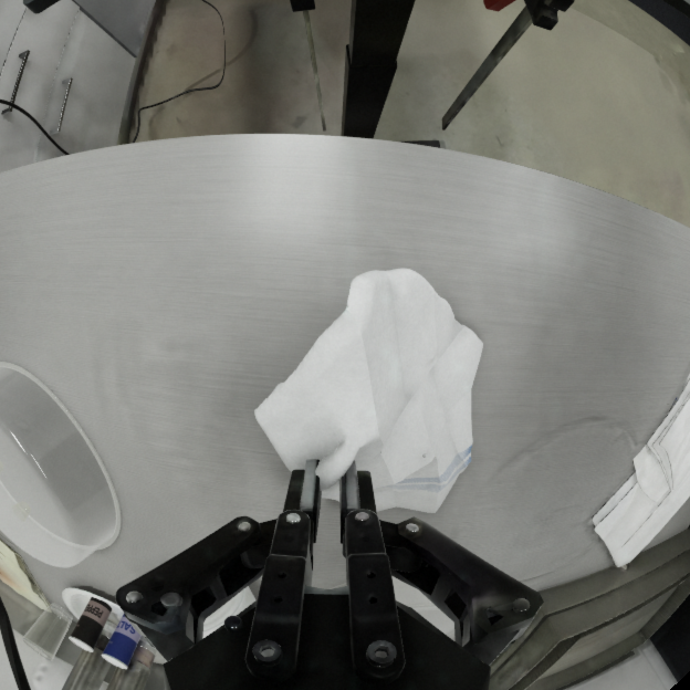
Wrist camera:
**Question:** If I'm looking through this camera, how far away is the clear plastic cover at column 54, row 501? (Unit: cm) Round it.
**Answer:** 21 cm

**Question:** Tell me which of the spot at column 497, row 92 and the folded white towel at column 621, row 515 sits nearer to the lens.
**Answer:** The folded white towel at column 621, row 515

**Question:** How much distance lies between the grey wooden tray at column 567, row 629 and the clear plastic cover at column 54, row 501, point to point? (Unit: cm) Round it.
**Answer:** 58 cm

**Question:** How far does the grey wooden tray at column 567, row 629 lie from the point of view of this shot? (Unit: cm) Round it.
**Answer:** 27 cm

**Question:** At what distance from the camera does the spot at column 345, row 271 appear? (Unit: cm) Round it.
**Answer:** 23 cm

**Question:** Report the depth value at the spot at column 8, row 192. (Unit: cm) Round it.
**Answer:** 19 cm

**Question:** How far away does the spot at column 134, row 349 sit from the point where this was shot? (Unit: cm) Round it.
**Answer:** 24 cm

